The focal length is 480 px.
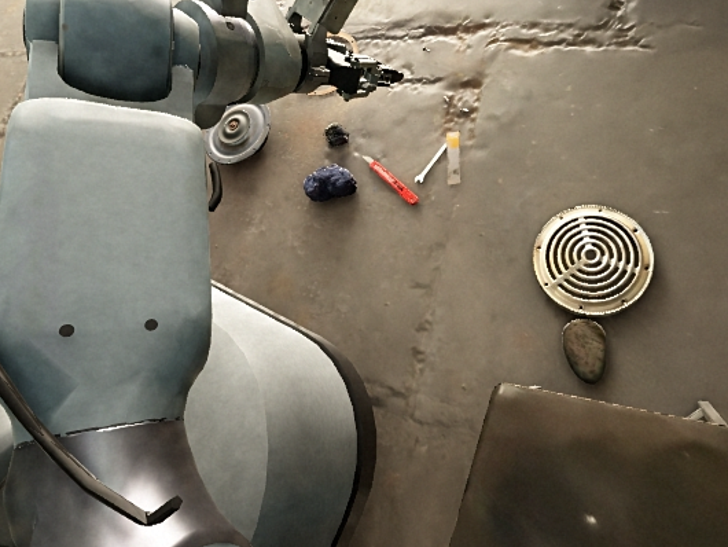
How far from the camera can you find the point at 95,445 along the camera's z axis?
0.227 metres

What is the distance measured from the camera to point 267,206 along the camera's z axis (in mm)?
838

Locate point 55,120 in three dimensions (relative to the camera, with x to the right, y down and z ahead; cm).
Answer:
(-16.0, -8.2, 26.3)

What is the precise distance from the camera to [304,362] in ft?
1.712

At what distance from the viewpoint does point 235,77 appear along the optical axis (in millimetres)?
362

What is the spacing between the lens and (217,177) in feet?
1.166

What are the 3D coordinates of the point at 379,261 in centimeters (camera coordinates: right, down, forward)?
(2.7, -2.1, 72.2)

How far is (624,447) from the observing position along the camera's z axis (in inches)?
15.37

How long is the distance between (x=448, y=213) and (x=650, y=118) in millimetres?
312

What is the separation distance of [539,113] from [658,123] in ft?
0.539

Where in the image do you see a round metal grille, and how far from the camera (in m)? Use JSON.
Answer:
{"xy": [643, 241], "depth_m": 0.560}

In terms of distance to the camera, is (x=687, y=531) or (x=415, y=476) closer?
(x=687, y=531)

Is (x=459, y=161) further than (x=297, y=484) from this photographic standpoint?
Yes

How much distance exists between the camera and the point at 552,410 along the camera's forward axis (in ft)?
1.376

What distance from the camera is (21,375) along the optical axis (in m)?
0.229

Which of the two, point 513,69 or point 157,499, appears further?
point 513,69

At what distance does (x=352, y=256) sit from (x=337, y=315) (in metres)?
0.093

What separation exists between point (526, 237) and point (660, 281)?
0.174 meters
